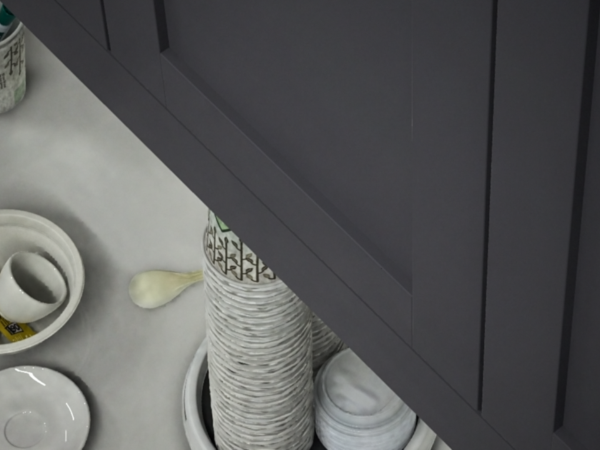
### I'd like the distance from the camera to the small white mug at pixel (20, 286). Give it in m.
2.57

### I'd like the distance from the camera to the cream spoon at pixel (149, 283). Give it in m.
2.57

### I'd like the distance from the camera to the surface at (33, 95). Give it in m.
2.71

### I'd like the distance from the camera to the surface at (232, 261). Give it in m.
2.18

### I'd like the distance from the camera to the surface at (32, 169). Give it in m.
2.66

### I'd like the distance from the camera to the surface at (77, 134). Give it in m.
2.68

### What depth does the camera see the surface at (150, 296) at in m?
2.57

